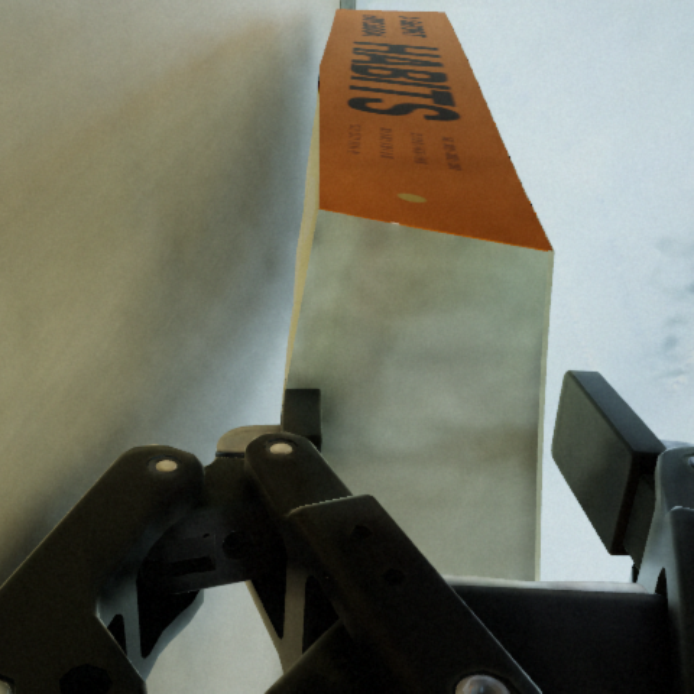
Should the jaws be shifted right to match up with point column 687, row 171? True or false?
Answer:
true
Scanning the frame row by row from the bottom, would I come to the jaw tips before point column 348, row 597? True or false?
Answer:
False.
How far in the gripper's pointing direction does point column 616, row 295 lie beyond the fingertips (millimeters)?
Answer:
Point column 616, row 295 is 312 mm ahead.
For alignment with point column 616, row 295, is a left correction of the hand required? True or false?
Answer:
false
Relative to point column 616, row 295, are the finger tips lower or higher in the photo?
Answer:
In the photo, the finger tips appear lower than point column 616, row 295.
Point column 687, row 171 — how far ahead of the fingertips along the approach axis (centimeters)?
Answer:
29.1 cm in the pointing direction.
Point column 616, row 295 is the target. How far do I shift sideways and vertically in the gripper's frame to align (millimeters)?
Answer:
It's 171 mm to the right and 74 mm down.
